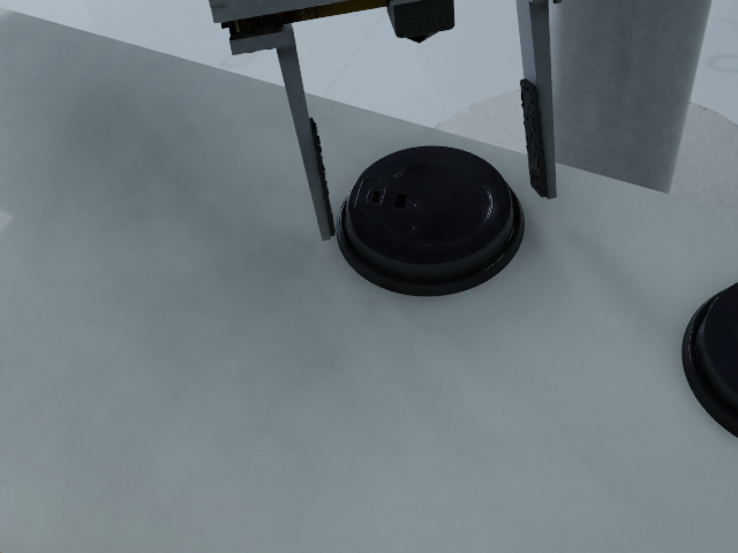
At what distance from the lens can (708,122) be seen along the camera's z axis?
1256mm

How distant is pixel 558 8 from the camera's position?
0.884 meters

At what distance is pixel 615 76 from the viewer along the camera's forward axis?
35.44 inches

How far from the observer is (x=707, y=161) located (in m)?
1.212

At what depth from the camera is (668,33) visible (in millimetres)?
867

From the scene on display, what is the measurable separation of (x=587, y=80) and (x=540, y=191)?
497mm

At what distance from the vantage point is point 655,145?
0.975m

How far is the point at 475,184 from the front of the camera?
18.67 inches

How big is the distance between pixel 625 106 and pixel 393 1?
600mm

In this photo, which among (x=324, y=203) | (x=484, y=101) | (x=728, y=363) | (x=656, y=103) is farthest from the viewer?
(x=484, y=101)

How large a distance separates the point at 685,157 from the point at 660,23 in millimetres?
397

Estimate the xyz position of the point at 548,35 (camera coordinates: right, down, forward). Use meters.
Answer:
(0.078, -0.105, 0.428)

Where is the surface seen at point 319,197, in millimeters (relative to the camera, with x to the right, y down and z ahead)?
(-22, -35, 441)

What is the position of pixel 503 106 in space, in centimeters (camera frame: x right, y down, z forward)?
(17.8, -22.5, 130.6)

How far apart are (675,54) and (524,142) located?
379mm

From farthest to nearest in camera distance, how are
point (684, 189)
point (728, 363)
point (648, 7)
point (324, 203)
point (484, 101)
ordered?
point (484, 101)
point (684, 189)
point (648, 7)
point (324, 203)
point (728, 363)

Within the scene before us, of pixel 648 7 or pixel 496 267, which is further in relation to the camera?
pixel 648 7

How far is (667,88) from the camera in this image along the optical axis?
0.919 metres

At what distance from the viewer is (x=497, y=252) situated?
1.502 feet

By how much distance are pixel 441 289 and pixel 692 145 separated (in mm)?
882

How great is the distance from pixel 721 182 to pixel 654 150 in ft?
0.828

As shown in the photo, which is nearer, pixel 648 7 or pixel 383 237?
pixel 383 237

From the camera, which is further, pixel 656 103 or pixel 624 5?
pixel 656 103
